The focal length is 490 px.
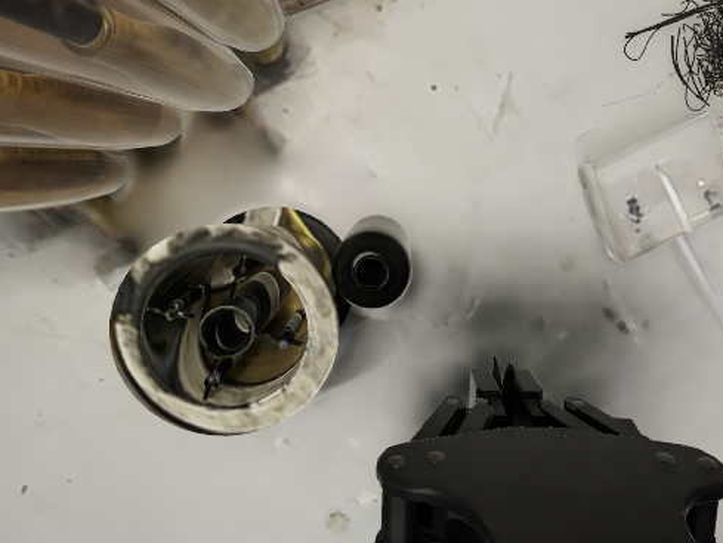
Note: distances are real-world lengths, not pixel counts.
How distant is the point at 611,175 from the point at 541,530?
0.504 ft

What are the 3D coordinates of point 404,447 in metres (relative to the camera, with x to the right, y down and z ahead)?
(0.012, 0.045, 0.133)

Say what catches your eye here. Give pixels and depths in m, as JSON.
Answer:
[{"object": "large flanged spool", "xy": [219, 323], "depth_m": 0.192}]

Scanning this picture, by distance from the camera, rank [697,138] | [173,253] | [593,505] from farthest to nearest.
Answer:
1. [697,138]
2. [173,253]
3. [593,505]

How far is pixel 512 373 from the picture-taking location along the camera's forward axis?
0.181 metres

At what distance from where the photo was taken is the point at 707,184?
19.7 centimetres

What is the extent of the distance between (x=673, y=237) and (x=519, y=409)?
0.357 feet

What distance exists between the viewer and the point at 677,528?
100 millimetres

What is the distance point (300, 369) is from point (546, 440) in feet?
0.278

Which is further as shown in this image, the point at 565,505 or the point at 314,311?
the point at 314,311

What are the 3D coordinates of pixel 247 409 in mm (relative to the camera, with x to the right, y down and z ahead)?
(-38, 47, 183)

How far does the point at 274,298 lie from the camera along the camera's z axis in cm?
20.6

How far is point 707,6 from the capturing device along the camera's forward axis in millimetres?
192

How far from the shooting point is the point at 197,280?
0.217 metres

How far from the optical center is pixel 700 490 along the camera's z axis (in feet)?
0.367

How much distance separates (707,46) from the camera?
19.4 cm

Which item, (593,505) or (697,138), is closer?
(593,505)

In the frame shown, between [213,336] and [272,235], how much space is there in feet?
0.146
